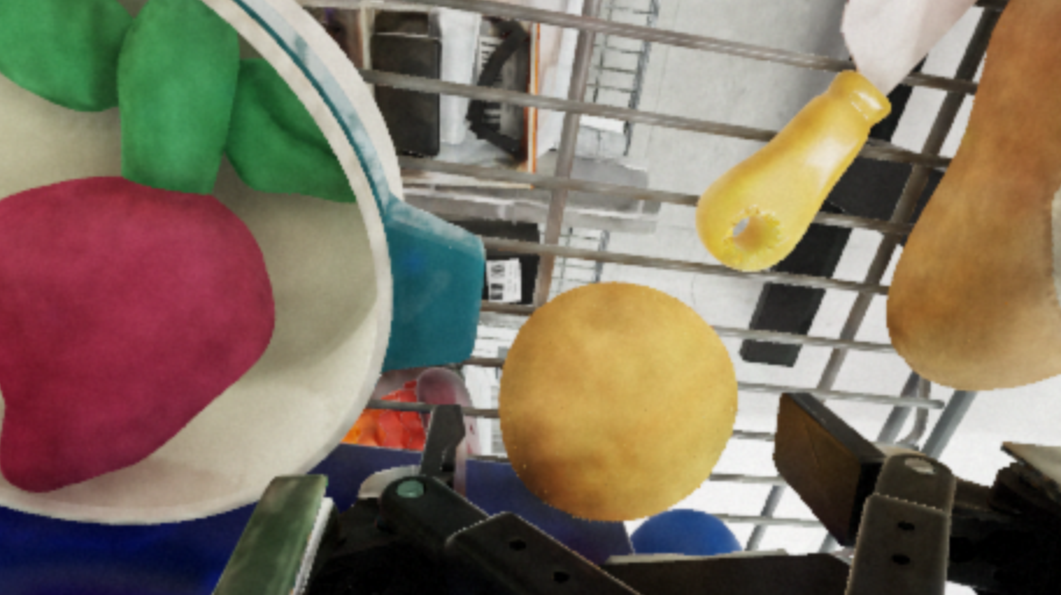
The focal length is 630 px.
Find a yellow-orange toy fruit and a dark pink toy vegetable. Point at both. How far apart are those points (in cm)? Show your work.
Yellow-orange toy fruit: at (580, 375), depth ≈ 14.5 cm
Dark pink toy vegetable: at (89, 331), depth ≈ 12.8 cm
Difference across the image ≈ 10.1 cm
Depth difference = 14.5 - 12.8 = 1.7 cm
Distance = √(difference across the image² + depth difference²) = √(10.1² + 1.7²) = 10.2 cm
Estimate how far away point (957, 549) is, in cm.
11.7
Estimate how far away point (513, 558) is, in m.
0.090
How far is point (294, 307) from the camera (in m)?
0.185
